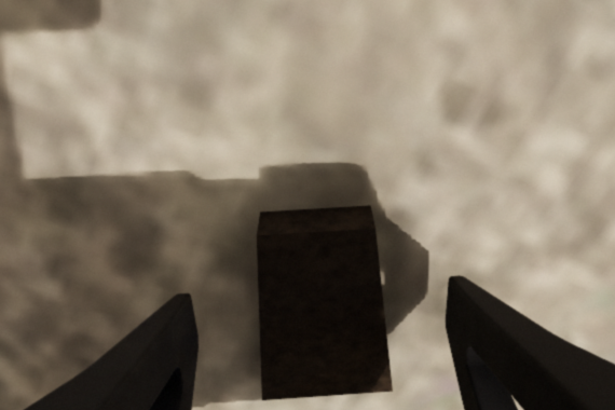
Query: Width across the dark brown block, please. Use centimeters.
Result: roughly 2.8 cm
